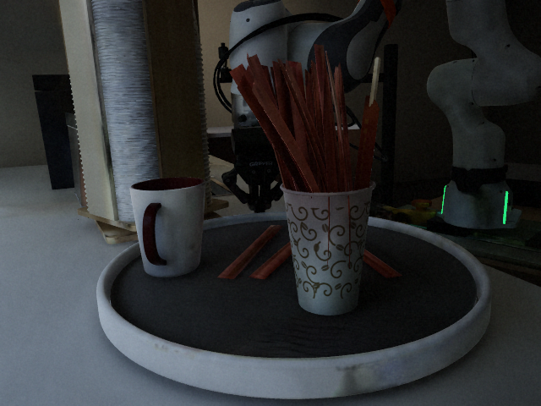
How far does the camera sit from the white patterned paper cup at [327, 286] in cm? Just the number. 38.4
Camera distance of the reddish-brown stick at [237, 265] in cm? Just the number. 51.8
Give me the range from the camera to the wooden cup holder at [178, 129]. Give it in cm. Just the number. 72.3
100 cm: is the point at [378, 245] farther than that from the camera? no
